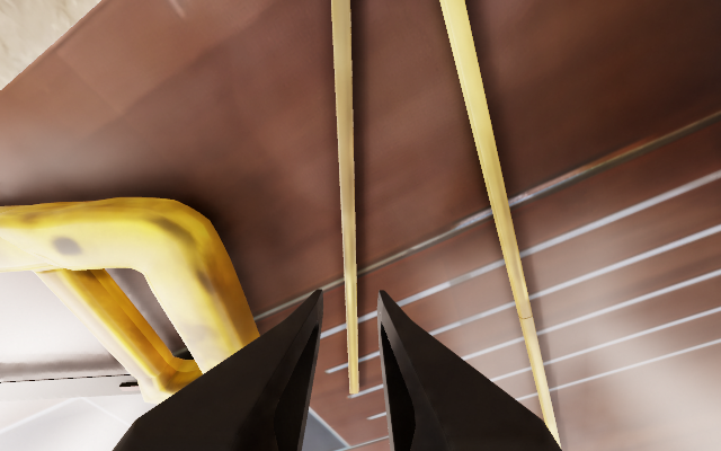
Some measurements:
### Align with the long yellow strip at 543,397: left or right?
right

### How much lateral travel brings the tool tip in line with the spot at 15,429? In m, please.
0.292 metres to the left

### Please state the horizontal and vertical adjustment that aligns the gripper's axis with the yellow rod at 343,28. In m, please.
0.001 metres to the left, 0.114 metres up

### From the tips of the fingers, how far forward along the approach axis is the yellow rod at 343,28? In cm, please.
1.6 centimetres

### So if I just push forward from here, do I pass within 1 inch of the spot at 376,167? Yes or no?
no

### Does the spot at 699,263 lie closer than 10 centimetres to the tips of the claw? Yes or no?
no

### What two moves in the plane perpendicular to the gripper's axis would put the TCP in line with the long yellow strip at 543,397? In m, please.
0.147 metres to the right, 0.111 metres down

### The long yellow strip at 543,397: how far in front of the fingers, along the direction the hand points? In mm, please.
14 millimetres

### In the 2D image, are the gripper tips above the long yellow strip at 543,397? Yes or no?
yes

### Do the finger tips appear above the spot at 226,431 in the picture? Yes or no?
yes

